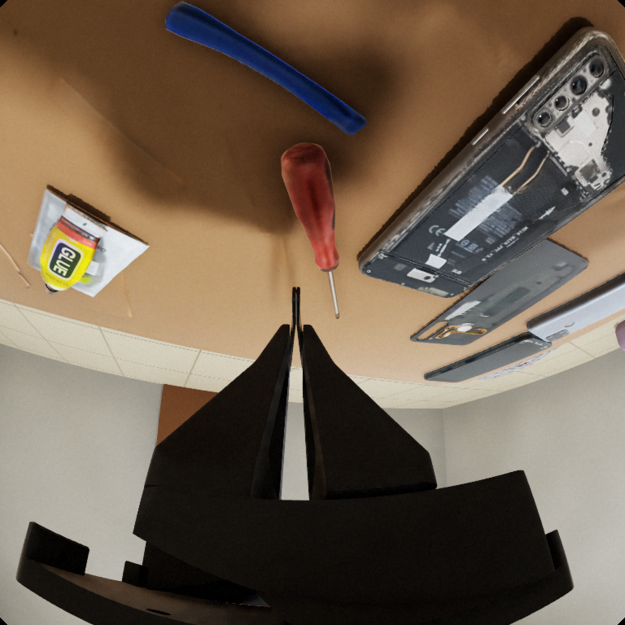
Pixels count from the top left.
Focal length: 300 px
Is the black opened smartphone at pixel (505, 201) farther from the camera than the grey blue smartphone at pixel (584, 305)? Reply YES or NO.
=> NO
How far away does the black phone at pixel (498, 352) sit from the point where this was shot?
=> approximately 28.1 centimeters
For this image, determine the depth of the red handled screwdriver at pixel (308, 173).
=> approximately 9.0 centimeters
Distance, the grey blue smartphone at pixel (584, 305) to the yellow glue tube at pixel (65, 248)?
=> approximately 36.9 centimeters
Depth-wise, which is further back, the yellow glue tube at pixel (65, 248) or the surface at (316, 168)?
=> the yellow glue tube at pixel (65, 248)
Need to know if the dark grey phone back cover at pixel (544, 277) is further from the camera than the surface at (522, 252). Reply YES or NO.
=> YES
